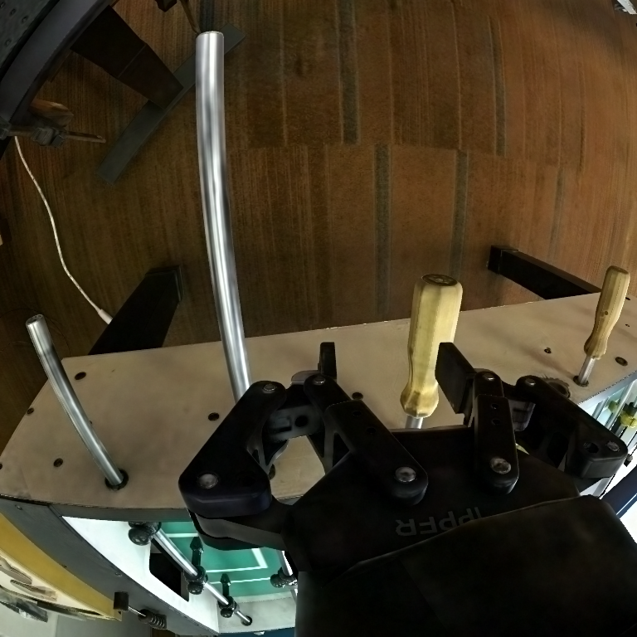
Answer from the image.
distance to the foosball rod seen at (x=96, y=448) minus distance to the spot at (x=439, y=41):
-0.56 m
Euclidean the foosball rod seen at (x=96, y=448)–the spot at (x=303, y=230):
0.89 m
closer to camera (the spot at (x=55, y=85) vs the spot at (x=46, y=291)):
The spot at (x=55, y=85)
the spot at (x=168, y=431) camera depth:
0.32 m
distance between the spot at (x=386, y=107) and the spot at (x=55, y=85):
1.10 m
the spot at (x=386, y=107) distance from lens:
0.87 m
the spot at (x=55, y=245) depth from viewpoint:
0.82 m
